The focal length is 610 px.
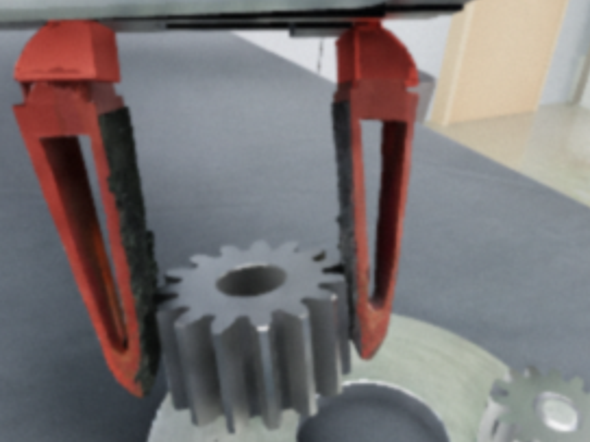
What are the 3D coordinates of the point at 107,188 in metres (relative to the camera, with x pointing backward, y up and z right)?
(-0.127, 0.006, -0.035)

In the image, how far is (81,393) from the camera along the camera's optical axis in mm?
220

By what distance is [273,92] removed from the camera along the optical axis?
542mm

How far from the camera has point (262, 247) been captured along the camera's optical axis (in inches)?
6.19

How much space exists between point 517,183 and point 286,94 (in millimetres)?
221

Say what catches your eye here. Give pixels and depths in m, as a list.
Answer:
- silver planetary gear (292, 323): 0.126 m

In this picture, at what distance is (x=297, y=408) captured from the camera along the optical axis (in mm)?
136

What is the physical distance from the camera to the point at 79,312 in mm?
257

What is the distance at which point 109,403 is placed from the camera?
216 millimetres

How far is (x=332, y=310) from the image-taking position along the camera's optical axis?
5.16 inches

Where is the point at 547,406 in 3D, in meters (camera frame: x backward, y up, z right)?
(-0.178, -0.057, 0.078)

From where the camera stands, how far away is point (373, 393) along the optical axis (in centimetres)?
22.3
